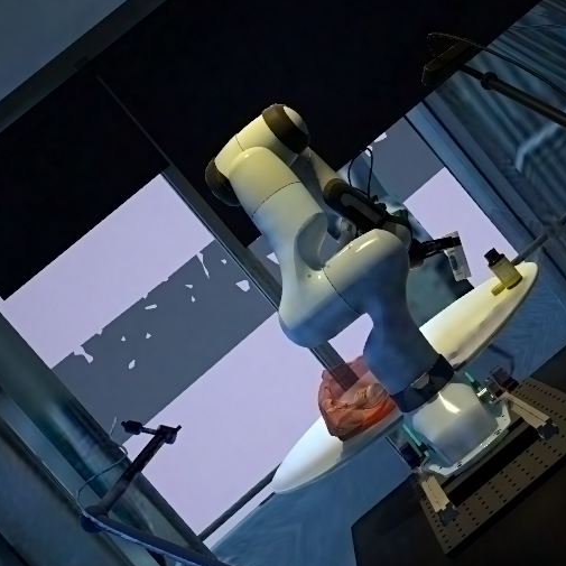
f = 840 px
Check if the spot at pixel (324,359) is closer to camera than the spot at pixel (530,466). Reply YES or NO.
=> NO
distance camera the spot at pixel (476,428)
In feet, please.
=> 4 ft
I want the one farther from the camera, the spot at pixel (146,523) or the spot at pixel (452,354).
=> The spot at pixel (146,523)
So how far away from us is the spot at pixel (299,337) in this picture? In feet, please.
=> 5 ft
